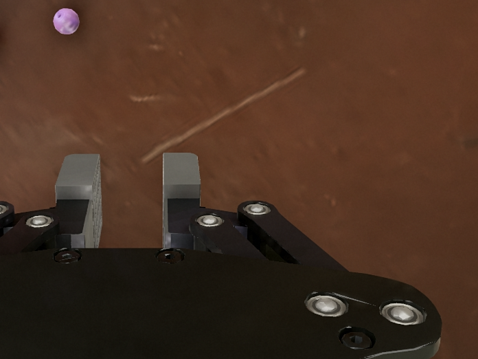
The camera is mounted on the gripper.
Q: Give the distance from the end effector fingertips to the lilac pearl bead near x=69, y=17. Answer in millimetres. Leave out the unit.
A: 50
Q: Work out how the tool tip must move in its own frame to touch the surface at x=459, y=318. Answer in millimetres. Leave out the unit. Count left and up and forward as positive.
A: [-101, -62, 40]
Q: Approach-axis distance from fingertips to the surface at x=362, y=198, please. Answer in millimetres. Leave out the unit.
A: 40
Q: Camera view: the surface at x=362, y=198 left or right of the gripper?
A: right
